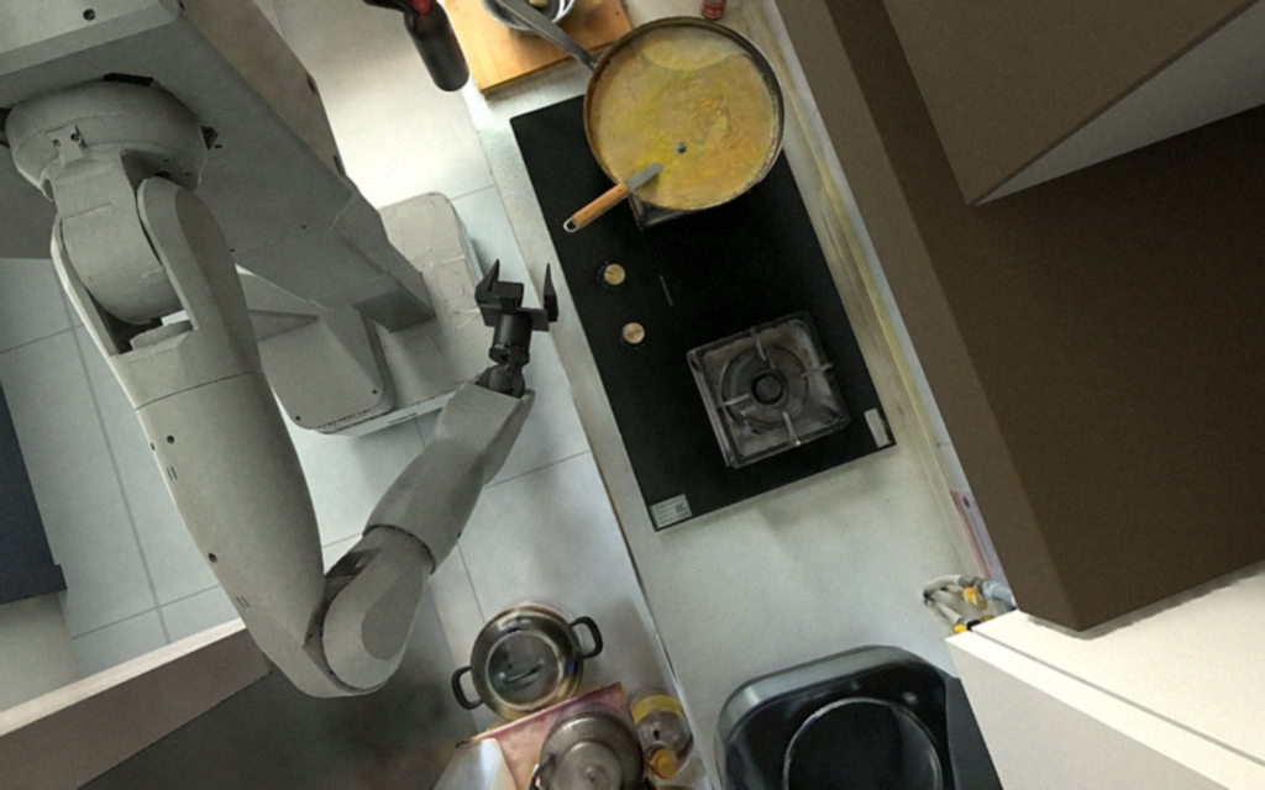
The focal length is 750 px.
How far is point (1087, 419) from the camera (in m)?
0.441
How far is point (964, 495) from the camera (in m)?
1.222
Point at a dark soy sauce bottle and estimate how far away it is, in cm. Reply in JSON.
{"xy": [441, 48], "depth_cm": 113.2}
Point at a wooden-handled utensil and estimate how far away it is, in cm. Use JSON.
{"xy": [581, 217], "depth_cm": 111.1}
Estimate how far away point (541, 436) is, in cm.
206.6
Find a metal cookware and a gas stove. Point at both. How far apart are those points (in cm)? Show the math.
Metal cookware: at (555, 610), depth ≈ 194.3 cm
Gas stove: at (839, 401), depth ≈ 124.4 cm
Gap across the image ≈ 77.5 cm
Depth gap = 194.3 − 124.4 = 69.9 cm
Total distance = √(gap across the image² + depth gap²) = √(77.5² + 69.9²) = 104.4 cm
